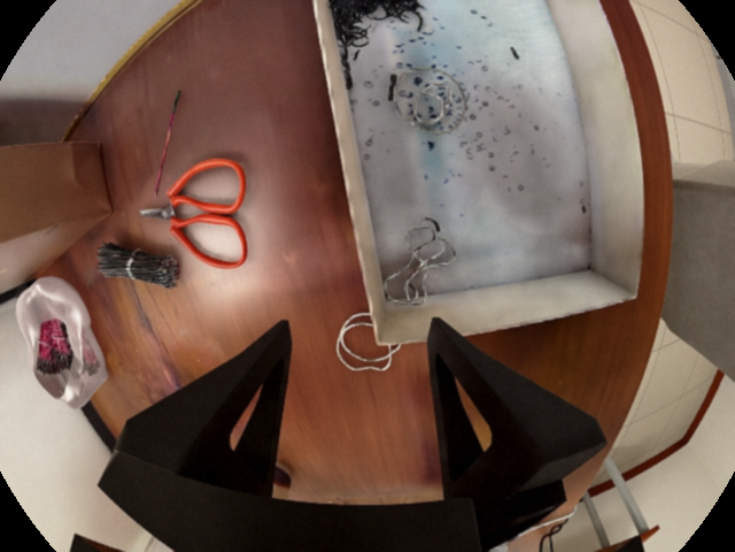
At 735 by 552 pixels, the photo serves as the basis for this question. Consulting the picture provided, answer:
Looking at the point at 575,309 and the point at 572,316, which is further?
the point at 572,316

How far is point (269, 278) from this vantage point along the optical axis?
0.195 meters

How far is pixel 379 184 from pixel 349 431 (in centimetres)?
21.0

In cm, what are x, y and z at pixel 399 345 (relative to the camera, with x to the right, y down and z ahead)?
(2.2, 4.9, 19.8)

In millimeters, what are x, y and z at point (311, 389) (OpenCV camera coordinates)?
(-46, 94, 223)

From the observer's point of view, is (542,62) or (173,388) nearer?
(542,62)

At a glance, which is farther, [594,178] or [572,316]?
[572,316]

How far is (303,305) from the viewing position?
0.199 meters

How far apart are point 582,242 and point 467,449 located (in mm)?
163

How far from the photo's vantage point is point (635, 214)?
109mm

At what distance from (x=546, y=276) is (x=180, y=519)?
0.214 metres

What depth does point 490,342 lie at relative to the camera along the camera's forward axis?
0.638ft

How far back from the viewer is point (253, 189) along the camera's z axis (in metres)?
0.177

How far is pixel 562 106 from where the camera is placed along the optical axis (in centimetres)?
13.5

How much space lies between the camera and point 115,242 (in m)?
0.202

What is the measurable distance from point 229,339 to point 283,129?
0.169 metres

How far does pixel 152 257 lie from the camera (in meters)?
0.184

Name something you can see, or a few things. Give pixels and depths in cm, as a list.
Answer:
- red handled scissors (177,232): 18.3 cm
